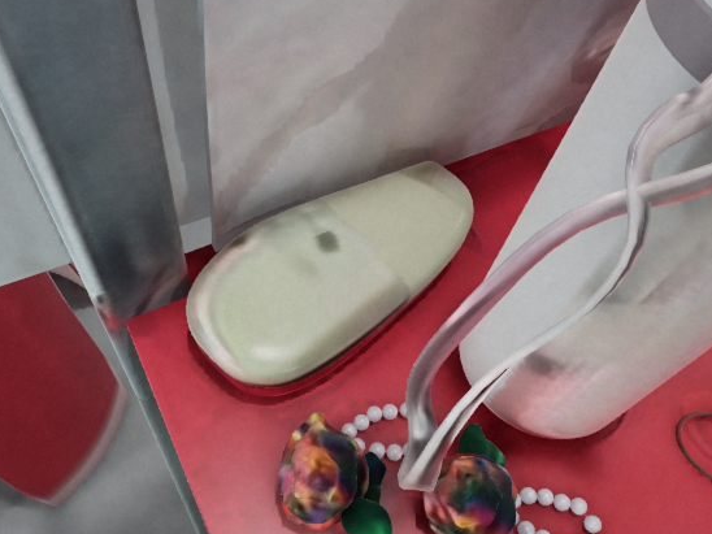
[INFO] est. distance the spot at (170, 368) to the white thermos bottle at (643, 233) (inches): 8.5
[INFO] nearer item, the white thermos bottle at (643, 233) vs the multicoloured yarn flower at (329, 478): white thermos bottle
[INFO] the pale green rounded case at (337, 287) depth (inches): 10.9
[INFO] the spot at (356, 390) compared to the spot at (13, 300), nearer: spot at (356, 390)
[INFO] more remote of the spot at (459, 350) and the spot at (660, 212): spot at (459, 350)
